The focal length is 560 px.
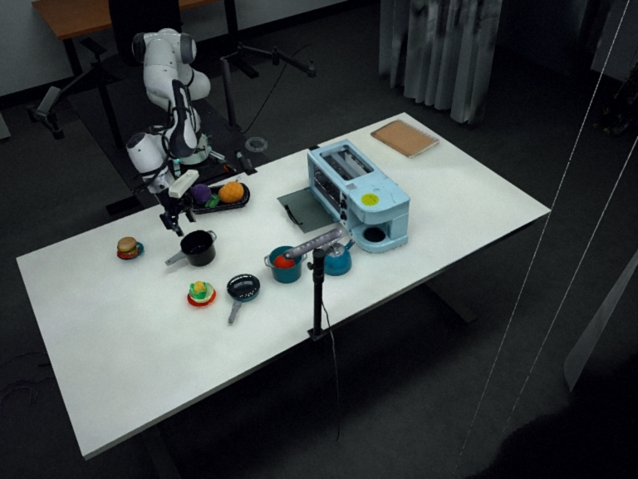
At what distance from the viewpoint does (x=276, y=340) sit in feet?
5.852

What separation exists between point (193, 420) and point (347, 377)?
701 millimetres

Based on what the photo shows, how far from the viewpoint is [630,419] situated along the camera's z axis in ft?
7.808

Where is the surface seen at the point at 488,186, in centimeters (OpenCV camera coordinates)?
(70.3, -21.8, 233.2)

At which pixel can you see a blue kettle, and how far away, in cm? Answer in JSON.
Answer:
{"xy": [335, 264], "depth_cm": 195.3}

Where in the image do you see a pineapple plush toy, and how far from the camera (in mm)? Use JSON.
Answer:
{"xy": [228, 192], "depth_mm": 2238}

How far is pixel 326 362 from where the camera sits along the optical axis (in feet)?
8.630

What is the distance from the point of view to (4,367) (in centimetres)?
265.6

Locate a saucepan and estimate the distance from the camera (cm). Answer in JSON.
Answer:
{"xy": [200, 249], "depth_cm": 208.3}

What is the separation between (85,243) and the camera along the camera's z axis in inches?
84.29

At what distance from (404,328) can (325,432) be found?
672 millimetres

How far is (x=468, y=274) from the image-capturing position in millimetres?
3019

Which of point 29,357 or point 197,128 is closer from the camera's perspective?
point 197,128

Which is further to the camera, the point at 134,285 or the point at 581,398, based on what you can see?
the point at 581,398

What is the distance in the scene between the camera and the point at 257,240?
6.977ft

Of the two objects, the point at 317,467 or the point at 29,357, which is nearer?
the point at 317,467

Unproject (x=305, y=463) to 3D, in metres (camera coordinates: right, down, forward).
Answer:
(-0.055, 0.904, 2.276)

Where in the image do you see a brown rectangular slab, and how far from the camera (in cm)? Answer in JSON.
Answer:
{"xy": [405, 132], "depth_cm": 262.2}

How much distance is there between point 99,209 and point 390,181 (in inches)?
86.28

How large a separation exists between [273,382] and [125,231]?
94.8cm

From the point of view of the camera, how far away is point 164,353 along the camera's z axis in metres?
1.760

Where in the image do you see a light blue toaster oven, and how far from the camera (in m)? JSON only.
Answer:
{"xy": [380, 214], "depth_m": 1.936}

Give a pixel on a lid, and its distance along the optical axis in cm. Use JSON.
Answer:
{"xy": [238, 288], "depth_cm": 190.3}
